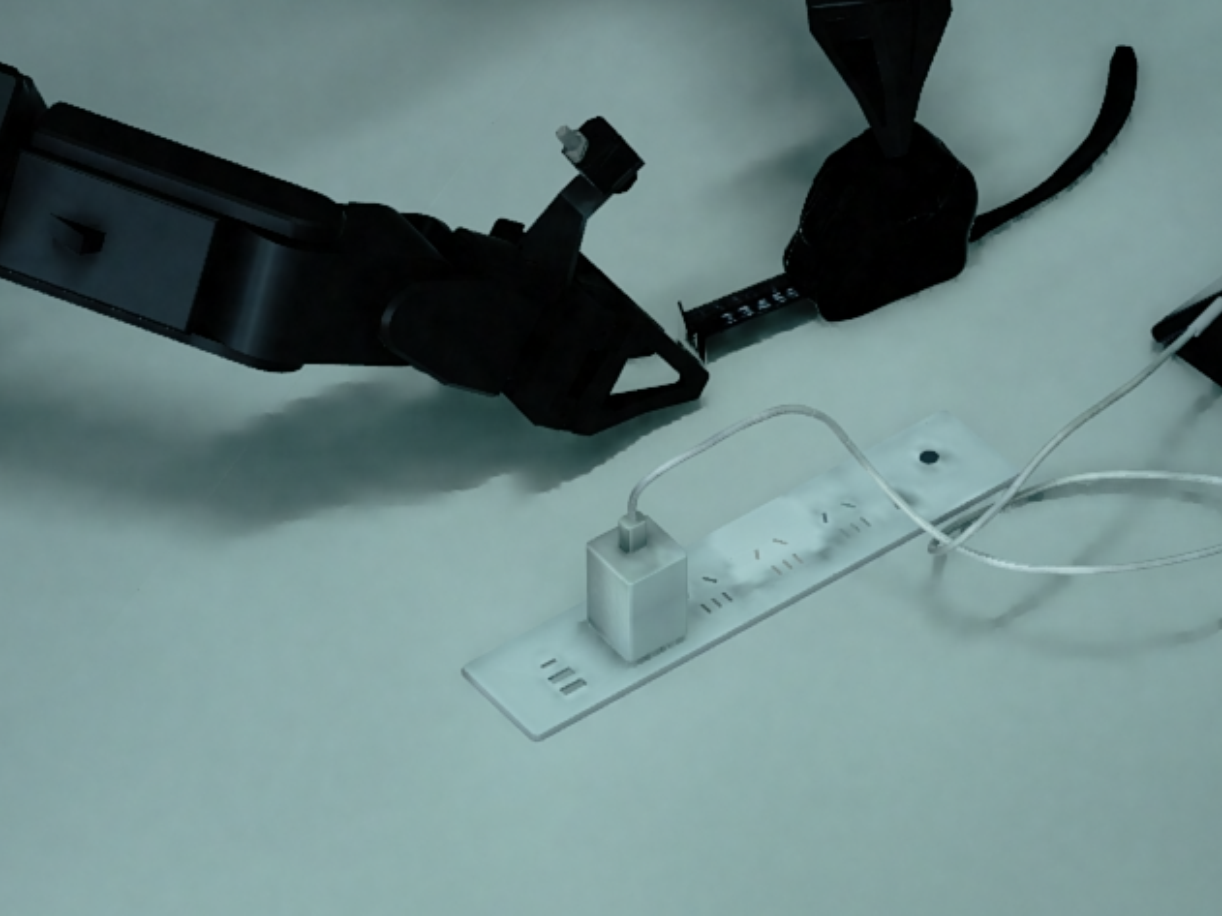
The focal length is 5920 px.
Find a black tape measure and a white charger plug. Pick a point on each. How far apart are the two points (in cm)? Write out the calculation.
Black tape measure: pixel (924, 210), depth ≈ 289.4 cm
White charger plug: pixel (641, 580), depth ≈ 270.5 cm
Offset in the image plane ≈ 22.1 cm
Depth offset = 289.4 − 270.5 = 18.9 cm
Total distance = √(offset in the image plane² + depth offset²) = √(22.1² + 18.9²) = 29.1 cm
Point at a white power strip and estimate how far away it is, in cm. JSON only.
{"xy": [855, 516], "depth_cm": 281.3}
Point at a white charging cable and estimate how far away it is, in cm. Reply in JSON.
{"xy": [984, 512], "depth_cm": 281.3}
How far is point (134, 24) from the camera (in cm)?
310.0
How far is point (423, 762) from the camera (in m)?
2.696
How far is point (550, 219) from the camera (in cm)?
281.5
